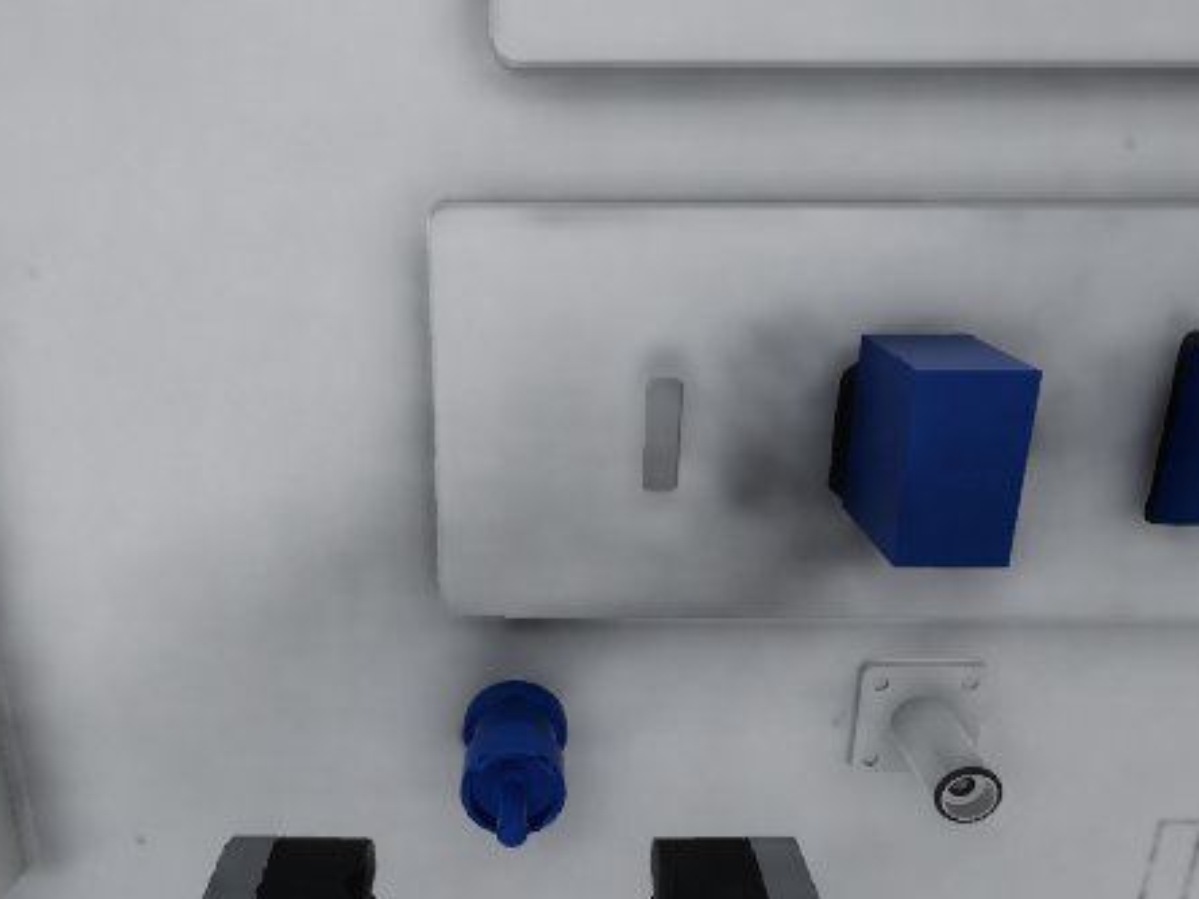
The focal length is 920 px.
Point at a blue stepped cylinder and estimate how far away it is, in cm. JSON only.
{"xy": [509, 719], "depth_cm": 12.3}
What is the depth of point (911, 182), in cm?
10.8
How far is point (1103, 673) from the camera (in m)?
0.128
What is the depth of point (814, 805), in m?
0.135
